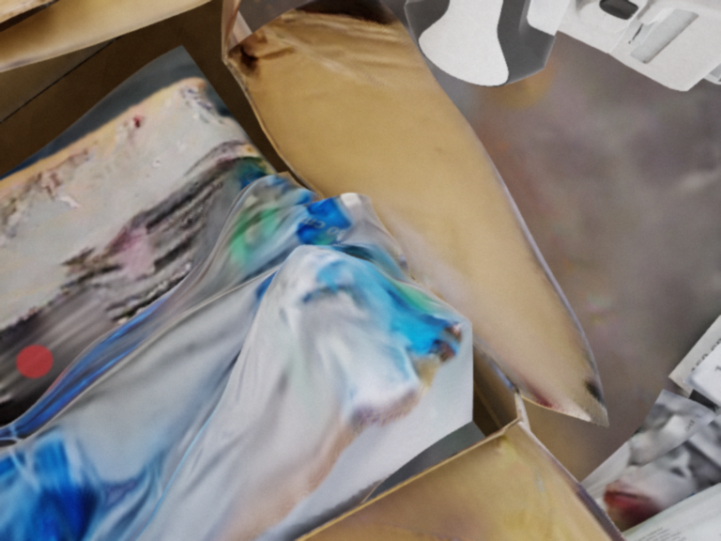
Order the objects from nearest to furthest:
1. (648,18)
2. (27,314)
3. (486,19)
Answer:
1. (486,19)
2. (648,18)
3. (27,314)

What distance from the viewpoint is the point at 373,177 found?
1.781m

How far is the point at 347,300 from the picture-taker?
1.602m

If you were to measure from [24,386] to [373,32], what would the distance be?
41.0cm

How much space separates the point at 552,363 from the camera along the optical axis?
177.0cm

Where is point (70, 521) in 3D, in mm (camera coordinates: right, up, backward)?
(-219, -190, -1776)

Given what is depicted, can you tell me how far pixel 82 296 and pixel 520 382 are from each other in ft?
1.364

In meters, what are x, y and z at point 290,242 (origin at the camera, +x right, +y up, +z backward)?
(-0.051, 0.020, -1.725)

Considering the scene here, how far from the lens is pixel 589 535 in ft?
5.264

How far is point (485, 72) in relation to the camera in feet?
5.013

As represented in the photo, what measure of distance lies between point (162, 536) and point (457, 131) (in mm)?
403

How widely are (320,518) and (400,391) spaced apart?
4.79 inches

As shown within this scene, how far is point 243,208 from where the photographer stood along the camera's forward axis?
1.786 metres

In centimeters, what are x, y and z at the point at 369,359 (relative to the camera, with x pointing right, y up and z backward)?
(0.6, -6.0, -158.7)

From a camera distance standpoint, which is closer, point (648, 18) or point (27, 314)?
point (648, 18)

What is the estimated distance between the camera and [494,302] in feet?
5.764

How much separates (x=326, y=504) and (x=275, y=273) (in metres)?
0.176

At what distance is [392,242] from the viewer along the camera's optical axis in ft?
5.597

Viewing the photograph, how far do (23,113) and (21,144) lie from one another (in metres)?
0.027

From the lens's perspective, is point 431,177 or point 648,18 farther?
point 431,177

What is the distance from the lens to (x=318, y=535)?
1.632 metres

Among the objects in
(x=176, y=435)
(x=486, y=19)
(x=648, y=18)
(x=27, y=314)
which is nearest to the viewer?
(x=486, y=19)

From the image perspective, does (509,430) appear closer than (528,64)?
No
